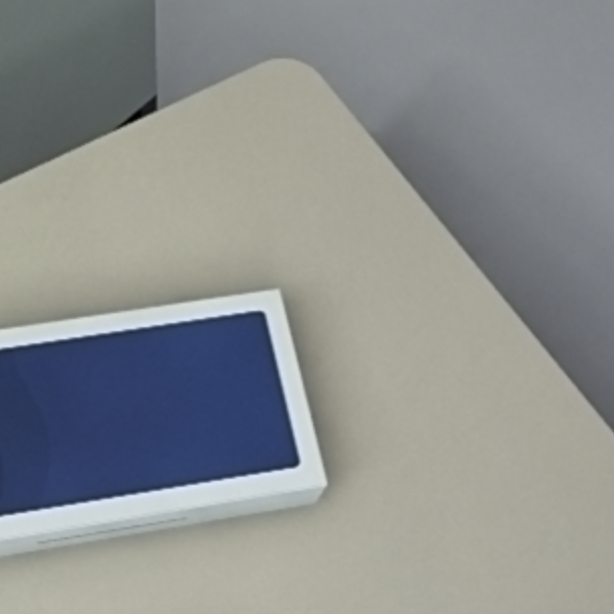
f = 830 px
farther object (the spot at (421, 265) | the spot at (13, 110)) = spot at (13, 110)
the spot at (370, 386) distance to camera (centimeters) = 37.6
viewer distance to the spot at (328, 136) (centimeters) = 43.9
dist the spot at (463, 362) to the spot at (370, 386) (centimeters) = 4.5
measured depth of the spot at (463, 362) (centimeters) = 38.9
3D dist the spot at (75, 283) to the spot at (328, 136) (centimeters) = 15.1
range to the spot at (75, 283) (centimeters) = 37.8
